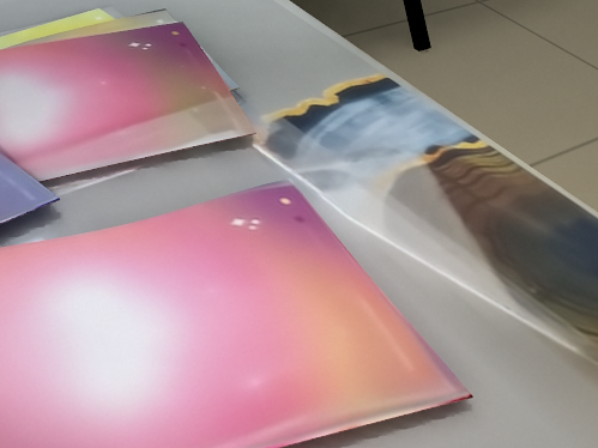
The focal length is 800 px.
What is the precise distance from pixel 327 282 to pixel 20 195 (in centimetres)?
9.5

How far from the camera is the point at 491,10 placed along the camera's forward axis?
6.967 ft

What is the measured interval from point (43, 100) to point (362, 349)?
148 mm

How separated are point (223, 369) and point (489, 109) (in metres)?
1.62

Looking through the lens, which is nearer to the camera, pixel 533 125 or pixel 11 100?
pixel 11 100

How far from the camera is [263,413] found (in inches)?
7.22

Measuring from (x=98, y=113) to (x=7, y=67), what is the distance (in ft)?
0.15

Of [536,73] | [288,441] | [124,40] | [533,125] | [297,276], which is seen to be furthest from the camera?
[536,73]

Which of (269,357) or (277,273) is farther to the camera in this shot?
(277,273)

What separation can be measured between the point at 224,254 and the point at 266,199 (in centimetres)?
2.8

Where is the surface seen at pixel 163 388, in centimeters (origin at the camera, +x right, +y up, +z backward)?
(-3.2, -3.9, -18.6)

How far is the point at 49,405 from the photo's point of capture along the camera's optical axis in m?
0.18

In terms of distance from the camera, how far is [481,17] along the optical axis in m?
2.08

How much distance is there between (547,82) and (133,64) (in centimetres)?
169.7

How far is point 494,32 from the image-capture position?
2.02m

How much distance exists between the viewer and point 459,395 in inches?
7.64

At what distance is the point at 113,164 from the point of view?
0.25 metres

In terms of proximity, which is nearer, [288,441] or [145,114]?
[288,441]

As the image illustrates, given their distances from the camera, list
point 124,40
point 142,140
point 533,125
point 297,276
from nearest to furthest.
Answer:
point 297,276 < point 142,140 < point 124,40 < point 533,125

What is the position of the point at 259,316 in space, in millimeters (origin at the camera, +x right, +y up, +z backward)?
(-10, -24, -206)

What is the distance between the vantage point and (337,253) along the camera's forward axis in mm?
227

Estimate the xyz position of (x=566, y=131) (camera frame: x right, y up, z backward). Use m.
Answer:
(0.560, 0.195, -1.693)

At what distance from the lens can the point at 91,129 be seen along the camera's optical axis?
0.869 ft
